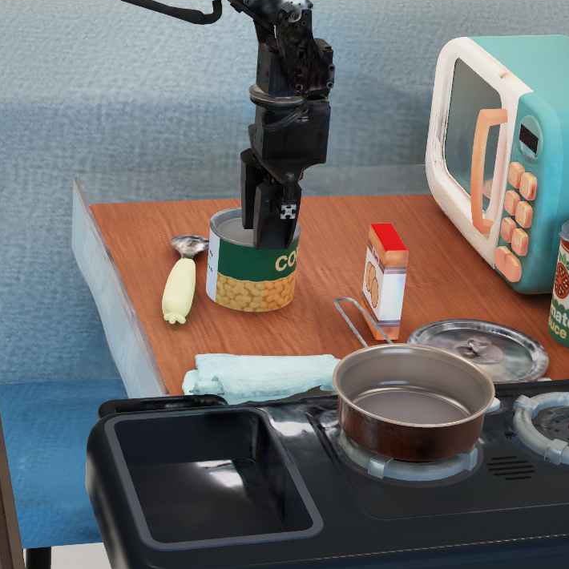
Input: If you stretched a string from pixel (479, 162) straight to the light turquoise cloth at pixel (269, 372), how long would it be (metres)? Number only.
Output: 0.27
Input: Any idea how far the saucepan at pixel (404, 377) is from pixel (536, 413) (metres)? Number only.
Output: 0.09
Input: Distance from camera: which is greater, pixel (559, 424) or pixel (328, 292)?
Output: pixel (328, 292)
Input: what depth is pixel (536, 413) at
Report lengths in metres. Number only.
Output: 1.13
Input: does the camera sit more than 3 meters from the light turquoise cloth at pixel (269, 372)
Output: nope
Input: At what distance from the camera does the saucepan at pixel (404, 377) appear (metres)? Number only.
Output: 1.12
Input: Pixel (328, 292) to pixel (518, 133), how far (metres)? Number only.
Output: 0.19
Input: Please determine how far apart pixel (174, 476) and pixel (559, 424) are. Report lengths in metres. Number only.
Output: 0.24
